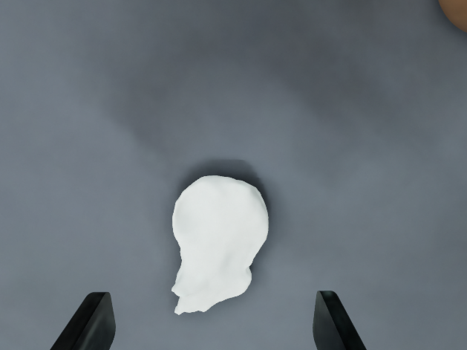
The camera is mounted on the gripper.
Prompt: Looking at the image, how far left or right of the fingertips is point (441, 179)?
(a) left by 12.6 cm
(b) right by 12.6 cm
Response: b

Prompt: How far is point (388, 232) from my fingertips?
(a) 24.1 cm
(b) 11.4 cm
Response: b

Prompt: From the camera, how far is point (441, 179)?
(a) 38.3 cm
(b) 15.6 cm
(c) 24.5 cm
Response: b

